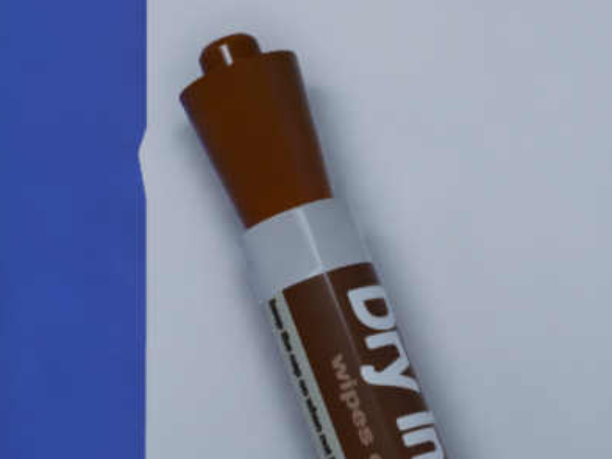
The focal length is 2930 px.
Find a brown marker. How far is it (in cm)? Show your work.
Position in the image: (344, 316)
Endpoints: (312, 442), (425, 398)
Span in the image = √((425 − 312)² + (442 − 398)²) = 121 px
Real span ≈ 1.7 cm
Depth = focal length × real span / span in the image = 2930 × 1.7 / 121 = 41.2 cm
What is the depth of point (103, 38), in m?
0.447
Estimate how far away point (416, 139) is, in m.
0.440
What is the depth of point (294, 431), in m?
0.431
